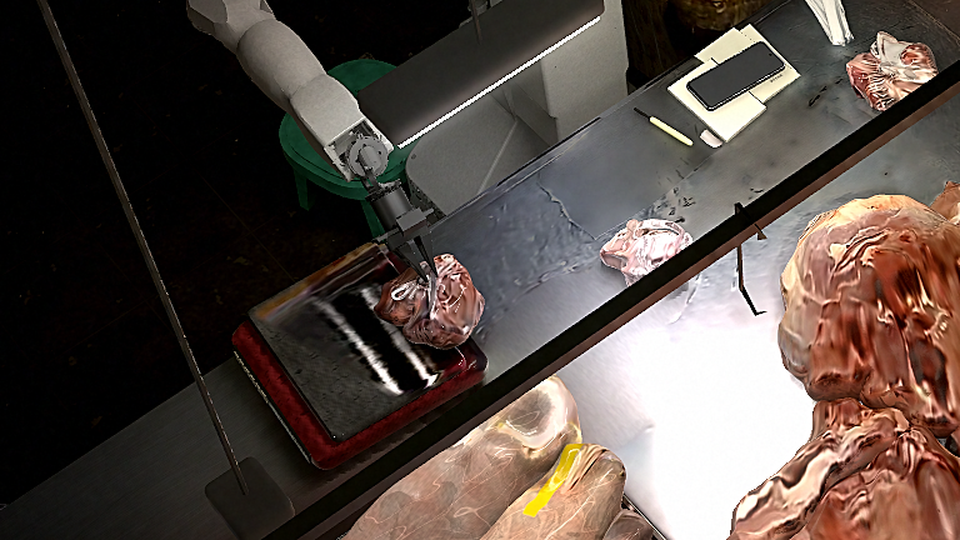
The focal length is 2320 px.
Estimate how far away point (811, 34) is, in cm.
414.9
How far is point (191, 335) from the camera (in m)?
4.935
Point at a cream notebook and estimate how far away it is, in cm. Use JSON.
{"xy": [740, 111], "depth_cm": 405.5}
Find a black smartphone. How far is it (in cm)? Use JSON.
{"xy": [739, 81], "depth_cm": 408.3}
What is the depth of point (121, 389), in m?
4.876
